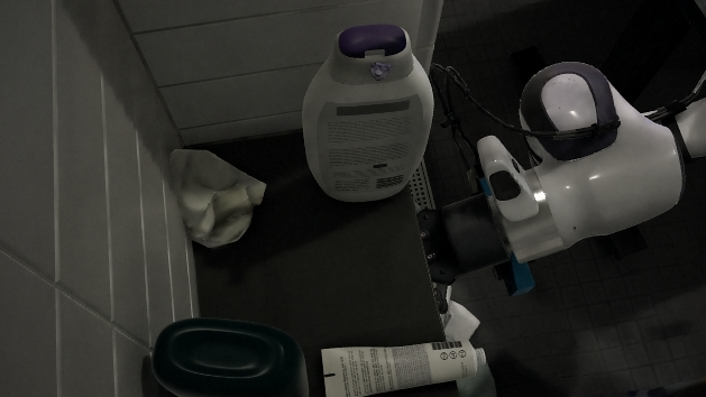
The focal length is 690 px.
The distance between the camera and the white crumpled cloth located at (x=231, y=199) comes out to 62.9 centimetres.
The distance from the camera to the tall white bottle located at (x=385, y=109) is 51.2 centimetres.
When the tube located at (x=436, y=359) and the spot at pixel (x=689, y=314) are compared by camera distance, the farther is the spot at pixel (x=689, y=314).
The tall white bottle located at (x=385, y=109) and the tube located at (x=436, y=359) are 21.2 centimetres apart.
